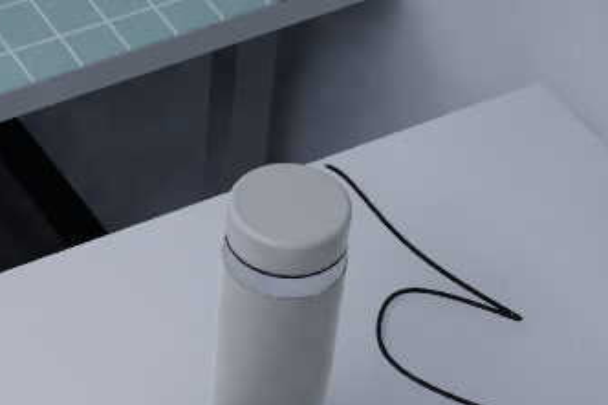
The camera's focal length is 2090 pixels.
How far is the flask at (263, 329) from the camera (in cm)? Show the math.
Physical size ≈ 6.7 cm
Opposite edges: (216, 324), (336, 339)
Size in pixels = √((336 − 216)² + (339 − 324)²) = 121 px
Distance = focal length × physical size / size in pixels = 2090 × 6.7 / 121 = 115.7 cm
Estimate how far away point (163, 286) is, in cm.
135.8
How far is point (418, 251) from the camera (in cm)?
137.8
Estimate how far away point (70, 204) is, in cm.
240.4
